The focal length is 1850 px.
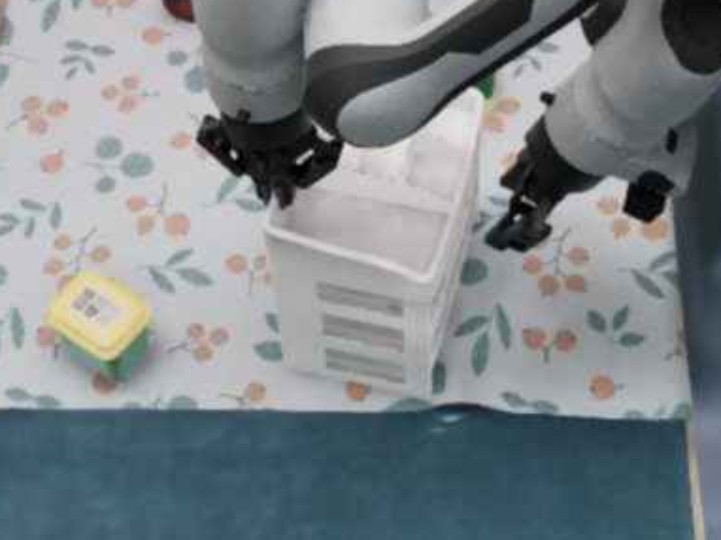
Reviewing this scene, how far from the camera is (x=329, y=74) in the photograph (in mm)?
1325

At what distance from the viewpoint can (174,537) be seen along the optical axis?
1.72m

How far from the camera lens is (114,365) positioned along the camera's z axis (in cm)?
177.6

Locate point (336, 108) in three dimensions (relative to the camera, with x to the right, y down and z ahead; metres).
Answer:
(-0.017, -0.116, 1.333)

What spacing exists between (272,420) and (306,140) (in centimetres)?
35.6

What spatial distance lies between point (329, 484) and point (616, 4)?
1.821ft

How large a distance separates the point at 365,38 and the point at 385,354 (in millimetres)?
477

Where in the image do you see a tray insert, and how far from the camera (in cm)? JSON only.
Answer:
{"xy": [380, 187], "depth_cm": 166.6}

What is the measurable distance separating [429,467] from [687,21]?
0.55 metres

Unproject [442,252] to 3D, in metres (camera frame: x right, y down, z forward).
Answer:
(0.071, -0.016, 1.625)

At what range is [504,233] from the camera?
63.45 inches

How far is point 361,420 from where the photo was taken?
5.845 ft

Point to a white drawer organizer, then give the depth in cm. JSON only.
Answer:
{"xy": [352, 282], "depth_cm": 163.6}

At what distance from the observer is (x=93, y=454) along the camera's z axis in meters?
1.77

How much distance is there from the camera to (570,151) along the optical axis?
151.3 centimetres

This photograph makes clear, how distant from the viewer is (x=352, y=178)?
65.55 inches
